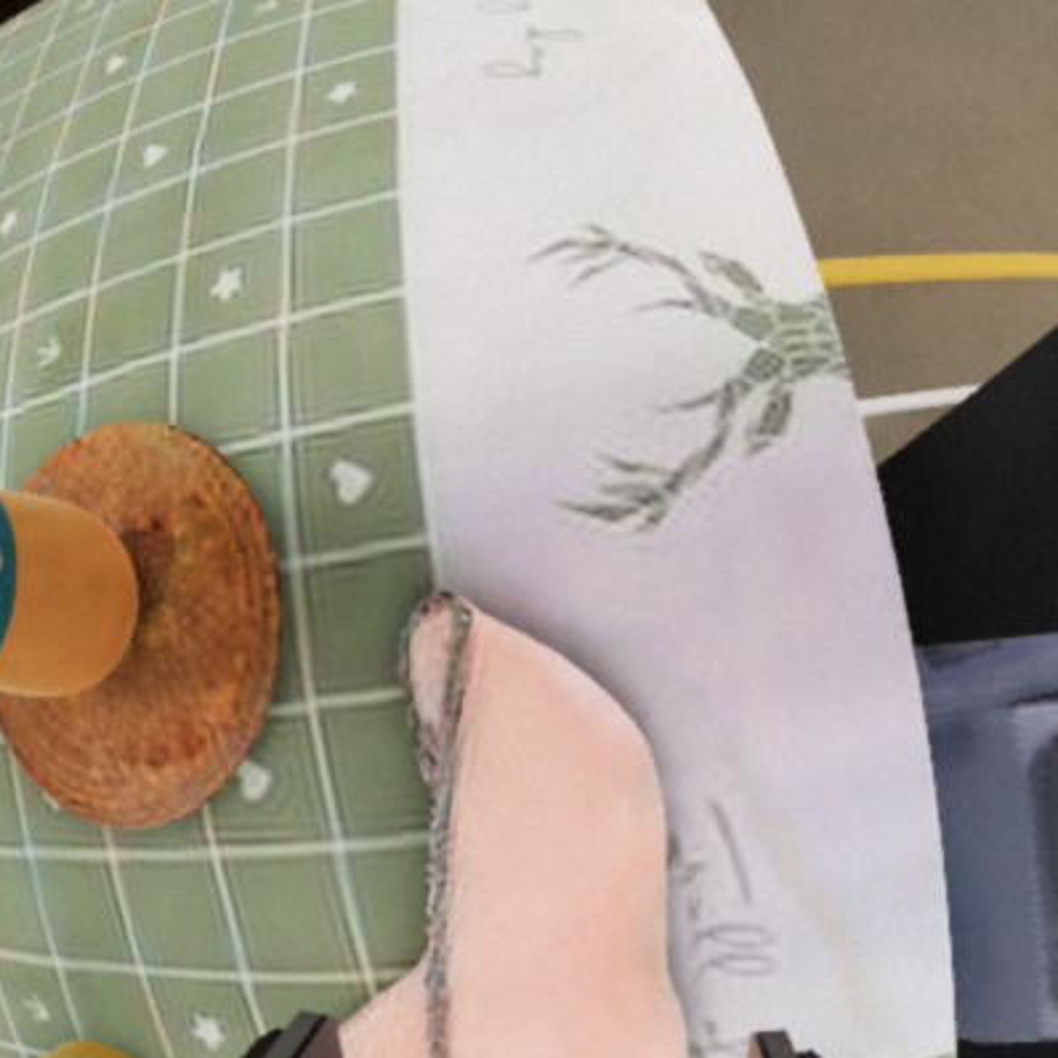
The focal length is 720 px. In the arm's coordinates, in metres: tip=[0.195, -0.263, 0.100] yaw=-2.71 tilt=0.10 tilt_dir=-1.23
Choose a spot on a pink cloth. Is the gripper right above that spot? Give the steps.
Pink cloth: pixel (559, 814)
Where the gripper would land: (560, 939)
Error right in the picture ≈ 0.000 m
Error up in the picture ≈ 0.040 m
Picture right, in the arm's axes = (cos(yaw), sin(yaw)) = (cos(-2.71), sin(-2.71)) = (-0.908, -0.418)
Picture up, in the arm's axes = (-sin(yaw), cos(yaw)) = (0.418, -0.908)
Move = error right * picture right + error up * picture up = 0.000 * (-0.908, -0.418) + 0.040 * (0.418, -0.908) = (0.017, -0.036) m
Target = tip + move = (0.195, -0.263) + (0.017, -0.036) = (0.212, -0.299) m
Distance to move = sqrt(0.017^2 + (-0.036)^2) = 0.040 m
Lined up (within 0.02 m)? 0.040 >= 0.02, so no
